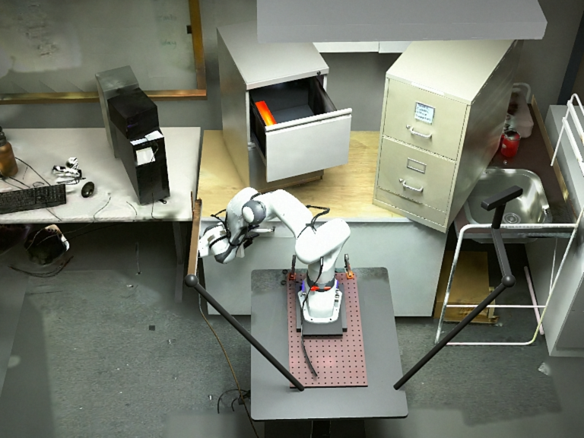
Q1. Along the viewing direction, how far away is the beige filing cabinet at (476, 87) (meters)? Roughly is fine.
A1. roughly 3.5 m

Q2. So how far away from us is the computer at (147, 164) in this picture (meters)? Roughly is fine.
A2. roughly 4.1 m

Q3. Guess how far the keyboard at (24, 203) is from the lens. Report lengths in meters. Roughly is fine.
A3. roughly 4.3 m

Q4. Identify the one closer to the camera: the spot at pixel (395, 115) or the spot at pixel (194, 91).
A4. the spot at pixel (395, 115)

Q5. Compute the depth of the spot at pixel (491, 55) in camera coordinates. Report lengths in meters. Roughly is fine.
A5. roughly 3.6 m

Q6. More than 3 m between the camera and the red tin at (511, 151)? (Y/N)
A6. Y

